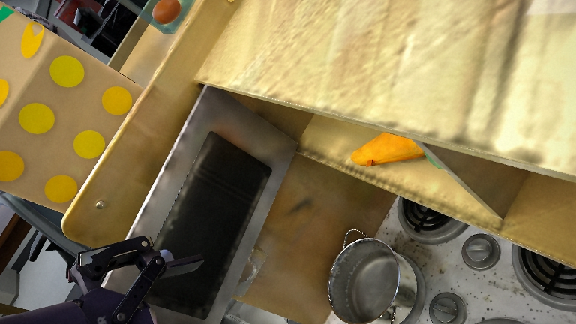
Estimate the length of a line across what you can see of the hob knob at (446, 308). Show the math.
Physical size ~ 3.4 cm
Edges: (437, 318), (454, 301)
Size in the image = sqrt((454 - 437)**2 + (318 - 301)**2) = 24 px
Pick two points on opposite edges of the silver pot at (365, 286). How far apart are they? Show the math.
Physical size ~ 13.5 cm
Edges: (331, 266), (413, 303)
Size in the image = sqrt((413 - 331)**2 + (303 - 266)**2) = 90 px
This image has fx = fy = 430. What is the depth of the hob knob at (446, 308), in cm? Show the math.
Distance from the camera = focal length * physical size / size in the image = 430 * 3.4 / 24 = 60.9 cm
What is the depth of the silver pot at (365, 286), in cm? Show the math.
Distance from the camera = focal length * physical size / size in the image = 430 * 13.5 / 90 = 64.5 cm
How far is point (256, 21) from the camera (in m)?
0.456
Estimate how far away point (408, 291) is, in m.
0.598
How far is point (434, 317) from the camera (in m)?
0.602
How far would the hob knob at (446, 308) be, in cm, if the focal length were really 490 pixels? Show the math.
Distance from the camera = focal length * physical size / size in the image = 490 * 3.4 / 24 = 69.4 cm
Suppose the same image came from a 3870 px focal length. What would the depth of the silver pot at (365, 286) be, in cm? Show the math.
Distance from the camera = focal length * physical size / size in the image = 3870 * 13.5 / 90 = 580.5 cm
